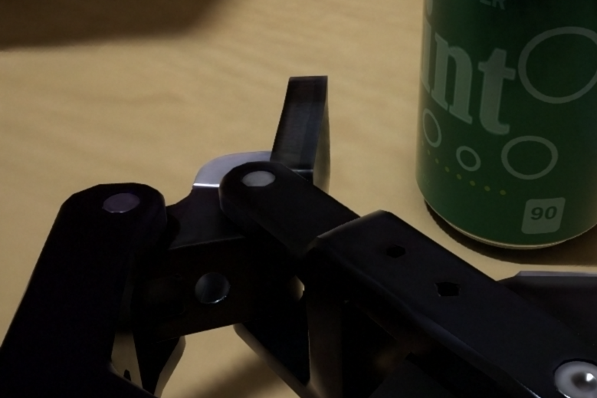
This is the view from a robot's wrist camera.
Query: Before grasping pixel (249,103), does the gripper need to go left? True or false?
Result: true
Query: Left or right of the gripper: pixel (270,119)?
Result: left
Query: What is the fingertip distance to the green can seen at (519,173) (centimetres)? Number only.
Result: 2.5
Query: Along the approach vector, what's the offset from the TCP to pixel (249,103) (centimetres)? Number only.
Result: 8.2
